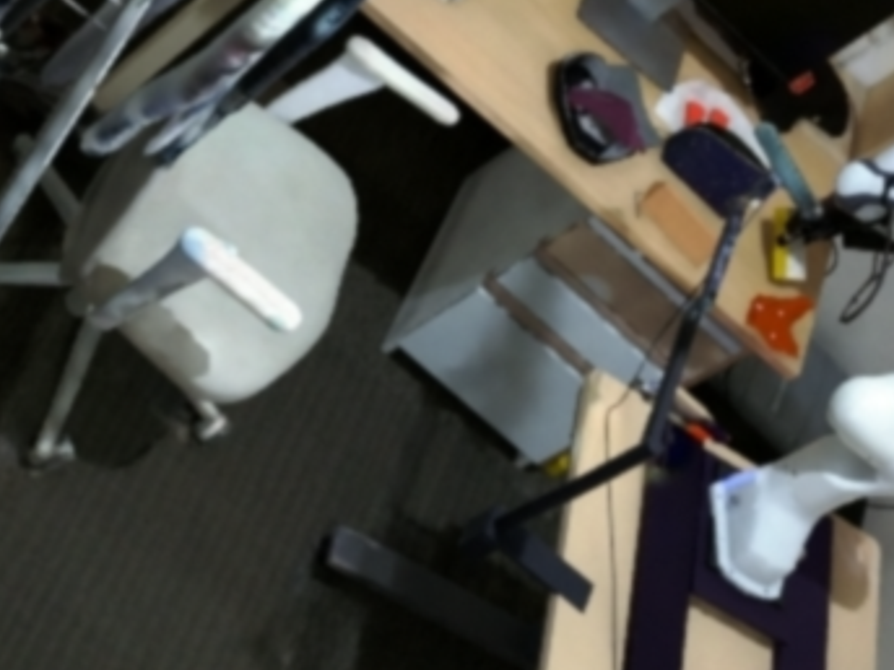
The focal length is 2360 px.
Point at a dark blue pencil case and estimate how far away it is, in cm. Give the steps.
Location: (713, 177)
Edges: (683, 181), (732, 132)
Size in the image = √((732 − 683)² + (181 − 132)²) = 69 px
Actual size ≈ 12.8 cm
Distance from the camera = focal length × actual size / size in the image = 2360 × 12.8 / 69 = 437.8 cm
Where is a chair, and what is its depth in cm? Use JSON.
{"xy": [198, 209], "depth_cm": 390.9}
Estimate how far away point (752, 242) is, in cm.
441.4
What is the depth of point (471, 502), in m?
4.705
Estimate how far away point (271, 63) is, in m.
3.432
